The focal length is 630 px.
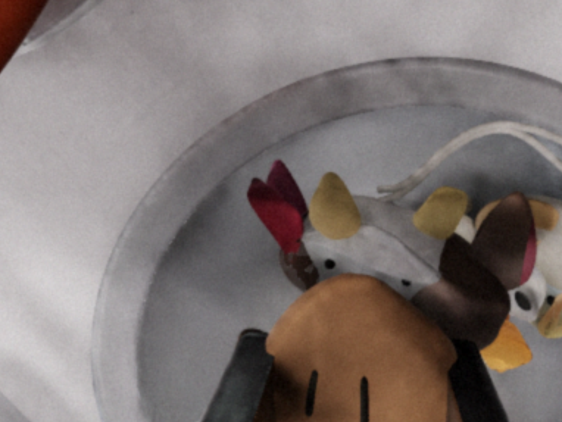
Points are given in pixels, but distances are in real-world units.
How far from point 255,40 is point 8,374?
10.8cm

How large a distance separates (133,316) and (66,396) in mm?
31

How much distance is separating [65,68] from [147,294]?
0.06 metres

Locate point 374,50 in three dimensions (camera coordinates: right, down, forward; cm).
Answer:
(2.1, -3.6, 13.9)

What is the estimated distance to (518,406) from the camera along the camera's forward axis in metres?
0.22

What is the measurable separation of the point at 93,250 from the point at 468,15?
10.6 cm

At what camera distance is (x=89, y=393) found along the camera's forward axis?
0.589 feet

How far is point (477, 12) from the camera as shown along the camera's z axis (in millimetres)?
134

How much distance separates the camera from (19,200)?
160mm

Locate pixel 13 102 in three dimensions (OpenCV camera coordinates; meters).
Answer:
(-0.060, -0.025, 0.151)

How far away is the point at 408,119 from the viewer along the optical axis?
18.2 centimetres

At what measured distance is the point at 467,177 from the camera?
0.20 metres

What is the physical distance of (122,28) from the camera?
0.14 m

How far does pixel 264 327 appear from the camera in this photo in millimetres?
226

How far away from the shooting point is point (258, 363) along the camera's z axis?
10.0 centimetres

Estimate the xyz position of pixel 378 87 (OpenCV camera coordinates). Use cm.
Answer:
(2.2, -2.8, 14.1)
